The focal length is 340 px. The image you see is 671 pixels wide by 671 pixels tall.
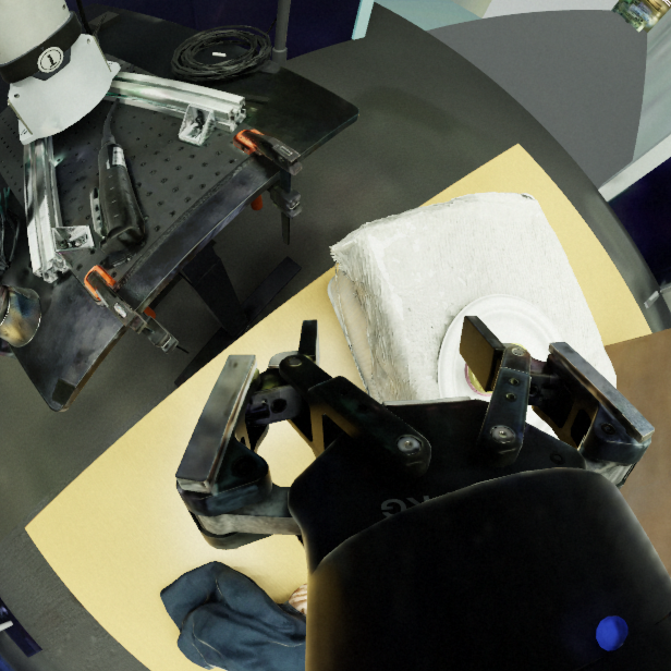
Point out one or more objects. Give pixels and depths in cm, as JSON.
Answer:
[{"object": "off-white cloth-covered block", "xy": [489, 233], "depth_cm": 35.3}, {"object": "black handheld controller", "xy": [117, 205], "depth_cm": 30.9}, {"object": "metal cup", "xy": [11, 321], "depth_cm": 26.8}]

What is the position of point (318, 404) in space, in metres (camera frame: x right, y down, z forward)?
(-0.005, 0.021, 0.099)

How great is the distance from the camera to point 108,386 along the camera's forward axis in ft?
3.476

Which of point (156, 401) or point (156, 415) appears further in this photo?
point (156, 401)

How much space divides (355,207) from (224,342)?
760mm

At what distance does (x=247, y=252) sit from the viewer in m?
1.239

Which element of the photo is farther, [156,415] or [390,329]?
[156,415]

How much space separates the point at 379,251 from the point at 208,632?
496mm

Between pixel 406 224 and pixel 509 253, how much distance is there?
0.134m

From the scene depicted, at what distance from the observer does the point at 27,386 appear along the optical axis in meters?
0.991

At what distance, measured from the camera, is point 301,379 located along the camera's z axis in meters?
0.111

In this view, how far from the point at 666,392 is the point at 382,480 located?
0.534m

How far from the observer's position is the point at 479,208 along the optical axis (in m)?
0.353

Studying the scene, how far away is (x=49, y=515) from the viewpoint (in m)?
0.341

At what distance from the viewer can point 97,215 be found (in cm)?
30.8

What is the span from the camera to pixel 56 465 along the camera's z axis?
95.3 cm

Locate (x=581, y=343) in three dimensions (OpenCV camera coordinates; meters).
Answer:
(0.306, 0.009, 0.344)

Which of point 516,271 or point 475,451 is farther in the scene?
point 516,271
